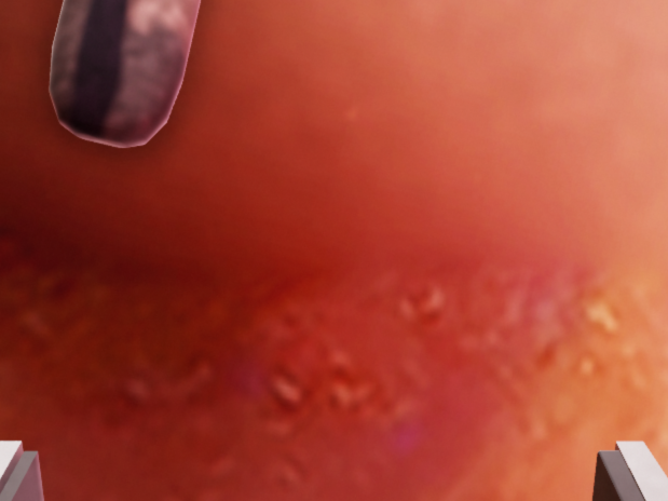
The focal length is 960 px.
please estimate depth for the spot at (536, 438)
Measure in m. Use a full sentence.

Relative to the camera, the spot at (536, 438) sits at a depth of 0.254 m.

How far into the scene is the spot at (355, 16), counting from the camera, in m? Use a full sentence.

From the lens, the spot at (355, 16) is about 0.248 m away.

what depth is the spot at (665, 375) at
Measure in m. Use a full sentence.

Relative to the camera, the spot at (665, 375) sits at a depth of 0.264 m.

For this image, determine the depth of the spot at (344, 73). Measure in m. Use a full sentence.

The z-distance from the camera to the spot at (344, 73) is 0.246 m.

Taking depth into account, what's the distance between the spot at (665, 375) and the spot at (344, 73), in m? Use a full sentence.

The spot at (665, 375) and the spot at (344, 73) are 0.120 m apart.

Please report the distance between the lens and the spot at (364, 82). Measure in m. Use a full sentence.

The range from the camera to the spot at (364, 82) is 0.247 m.

